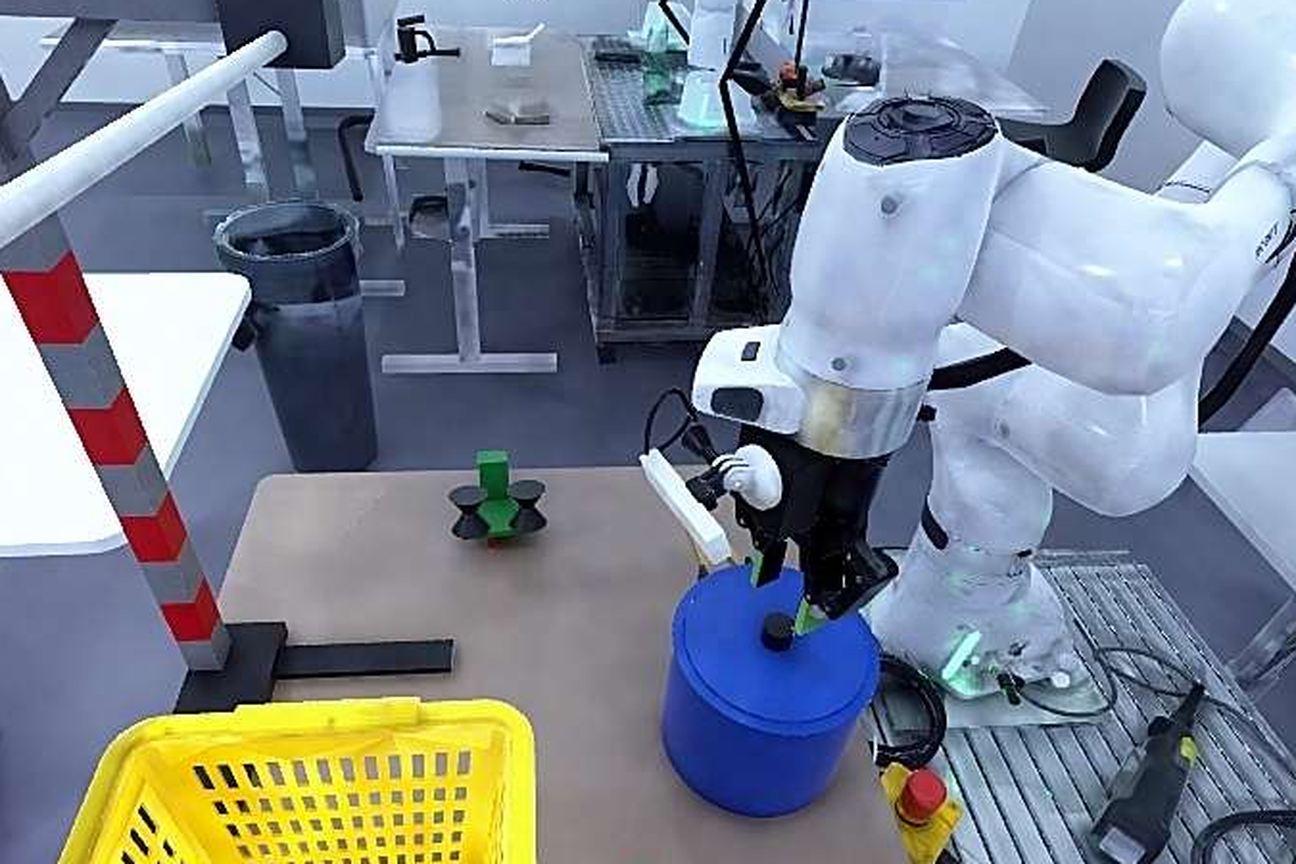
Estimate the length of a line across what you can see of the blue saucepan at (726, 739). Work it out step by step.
Physical span: about 14.6 cm
Opposite edges: (660, 715), (832, 777)
Span in the image = sqrt((832 - 660)^2 + (777 - 715)^2) = 183 px
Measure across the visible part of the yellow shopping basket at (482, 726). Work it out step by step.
Physical span: about 25.3 cm
Opposite edges: (63, 849), (535, 849)
Span in the image = 535 - 63 = 472 px
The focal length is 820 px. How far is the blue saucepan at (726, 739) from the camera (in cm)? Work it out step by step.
Distance = focal length * physical span / span in the image = 820 * 14.6 / 183 = 65.4 cm
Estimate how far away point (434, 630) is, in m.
0.80
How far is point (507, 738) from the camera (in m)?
0.52
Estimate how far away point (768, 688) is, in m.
0.61
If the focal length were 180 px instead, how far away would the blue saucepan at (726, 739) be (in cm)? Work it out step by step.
Distance = focal length * physical span / span in the image = 180 * 14.6 / 183 = 14.4 cm
